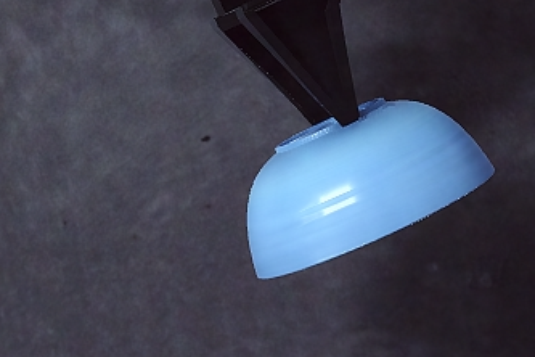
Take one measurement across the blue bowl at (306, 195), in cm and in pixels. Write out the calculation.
Physical size ~ 12.0 cm
Opposite edges: (247, 228), (462, 128)
Apparent size = sqrt((462 - 247)**2 + (228 - 128)**2) = 237 px
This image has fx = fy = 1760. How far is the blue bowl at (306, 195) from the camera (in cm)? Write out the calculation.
Distance from the camera = focal length * physical size / apparent size = 1760 * 12.0 / 237 = 89.1 cm
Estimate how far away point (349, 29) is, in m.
1.079
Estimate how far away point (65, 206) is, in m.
1.063
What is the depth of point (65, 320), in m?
1.042
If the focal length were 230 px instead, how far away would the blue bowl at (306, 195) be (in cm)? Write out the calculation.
Distance from the camera = focal length * physical size / apparent size = 230 * 12.0 / 237 = 11.6 cm
